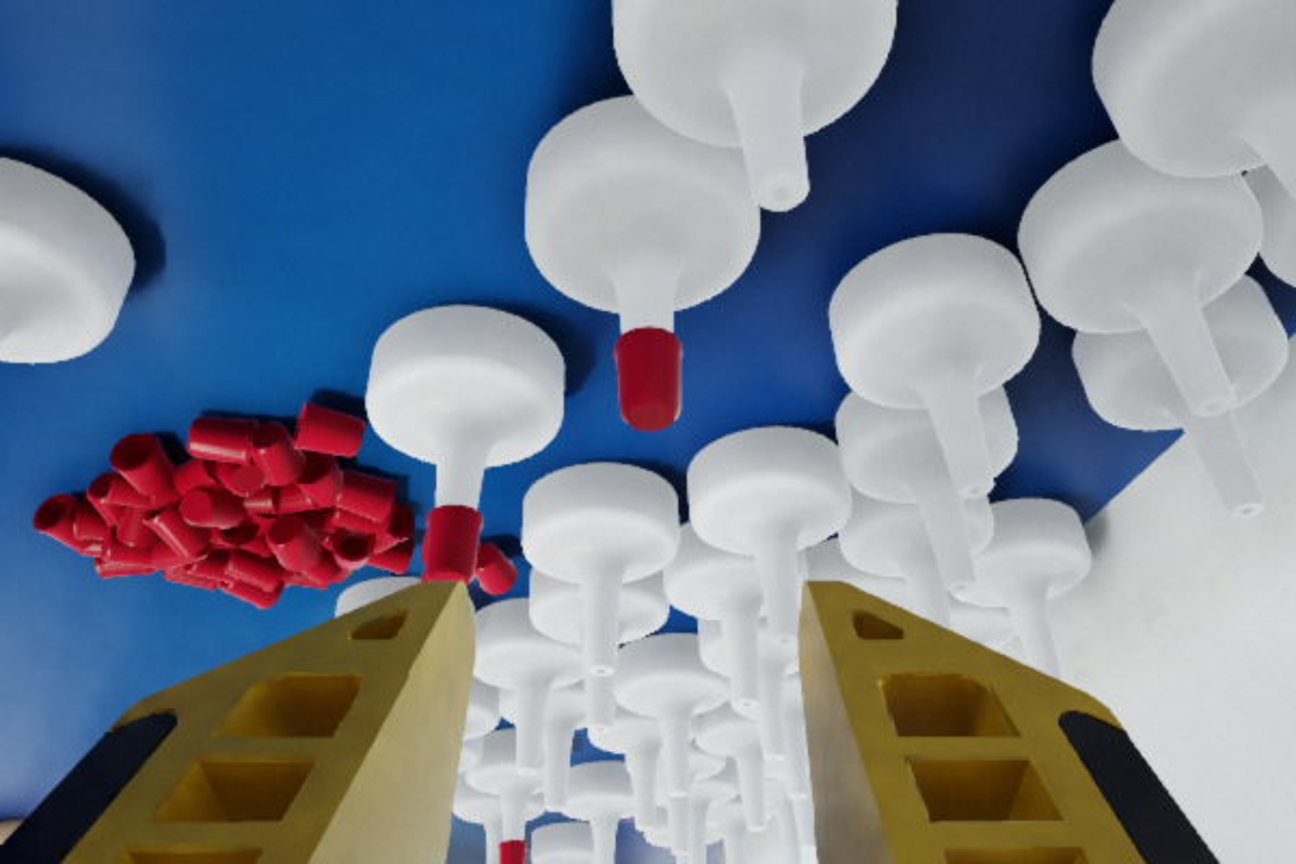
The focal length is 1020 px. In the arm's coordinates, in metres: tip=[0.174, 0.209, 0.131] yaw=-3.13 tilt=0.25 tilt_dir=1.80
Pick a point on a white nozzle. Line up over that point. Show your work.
White nozzle: pixel (558, 849)
Going straight down, the gripper lands at: (627, 282)
Gap right in the image ≈ -0.044 m
Gap up in the image ≈ -0.318 m
Image right, in the arm's axes = (cos(yaw), sin(yaw)) = (cos(-3.13), sin(-3.13)) = (-1.000, -0.012)
Image up, in the arm's axes = (-sin(yaw), cos(yaw)) = (0.012, -1.000)
Move = gap right × image right + gap up × image up = -0.044 × (-1.000, -0.012) + (-0.318) × (0.012, -1.000) = (0.040, 0.319) m
New position = tip + move = (0.174, 0.209) + (0.040, 0.319) = (0.214, 0.528) m
Length of the move = √(0.040² + 0.319²) = 0.321 m
Lined up already (within 0.02 m)? 0.321 ≥ 0.02, so no
